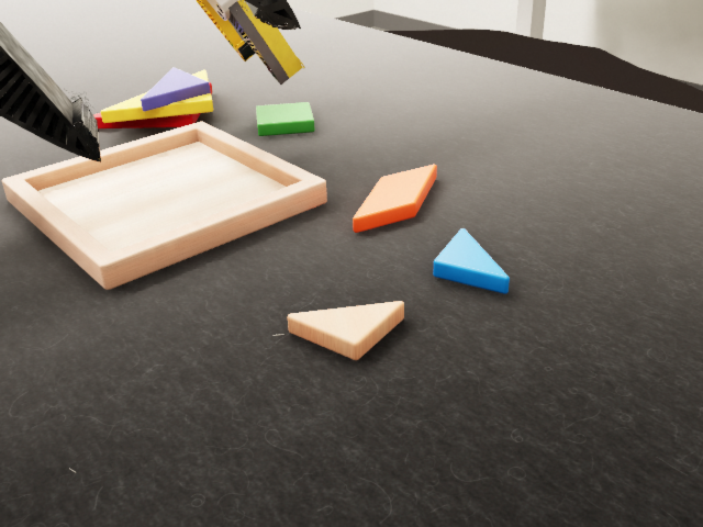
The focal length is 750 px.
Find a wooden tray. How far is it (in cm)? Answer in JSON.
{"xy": [143, 214], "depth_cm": 37.1}
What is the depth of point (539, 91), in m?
0.525
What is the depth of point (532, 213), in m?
0.368
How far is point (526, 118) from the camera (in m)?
0.482
